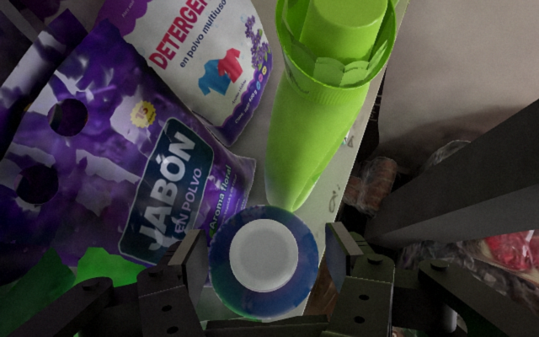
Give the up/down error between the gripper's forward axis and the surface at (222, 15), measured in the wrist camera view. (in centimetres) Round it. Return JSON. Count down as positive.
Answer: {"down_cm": -17}
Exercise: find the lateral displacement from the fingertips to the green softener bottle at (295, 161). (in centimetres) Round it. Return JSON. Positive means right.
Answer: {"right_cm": 2}
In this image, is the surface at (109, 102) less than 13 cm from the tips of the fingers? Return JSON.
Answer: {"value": false}
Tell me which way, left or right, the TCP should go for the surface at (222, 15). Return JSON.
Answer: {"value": "left"}
